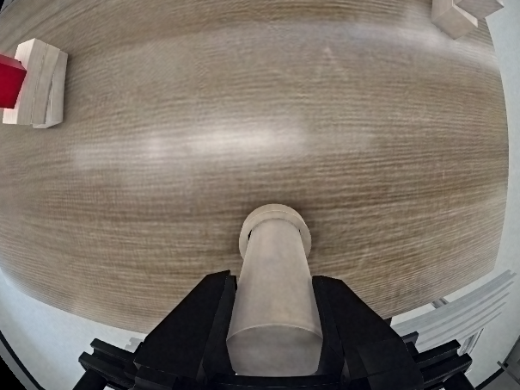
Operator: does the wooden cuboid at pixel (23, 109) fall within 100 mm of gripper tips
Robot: No.
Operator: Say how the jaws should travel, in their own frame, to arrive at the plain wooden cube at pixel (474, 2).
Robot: 140 mm to the right, then 162 mm up, then 32 mm forward.
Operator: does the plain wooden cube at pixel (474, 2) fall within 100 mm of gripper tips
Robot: No.
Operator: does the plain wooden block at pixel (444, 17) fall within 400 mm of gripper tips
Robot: Yes.
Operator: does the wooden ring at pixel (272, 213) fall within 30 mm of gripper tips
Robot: No.
